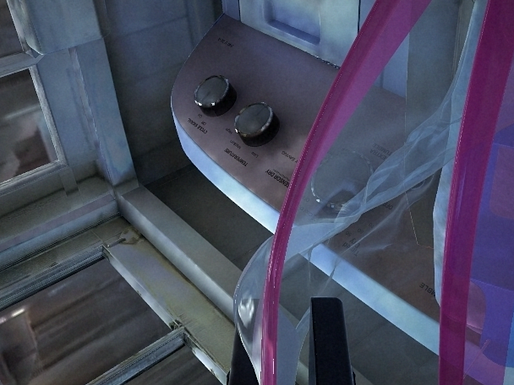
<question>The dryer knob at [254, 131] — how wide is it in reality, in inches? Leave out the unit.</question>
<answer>2.0</answer>
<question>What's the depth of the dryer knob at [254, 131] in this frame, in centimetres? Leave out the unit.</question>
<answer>68.4</answer>
